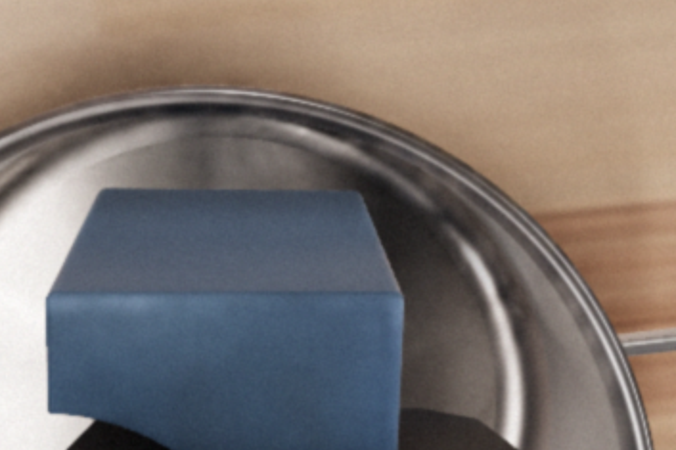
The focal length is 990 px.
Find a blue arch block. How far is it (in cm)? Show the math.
Pixel: (213, 349)
Edges: (46, 362), (401, 366)
Apparent size = sqrt((401 - 46)**2 + (366 - 362)**2) = 355 px
Real size ~ 3.0 cm
Distance = focal length * real size / apparent size = 990 * 3.0 / 355 = 8.4 cm
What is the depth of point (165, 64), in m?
0.130
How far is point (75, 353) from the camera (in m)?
0.082
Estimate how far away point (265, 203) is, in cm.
10.5
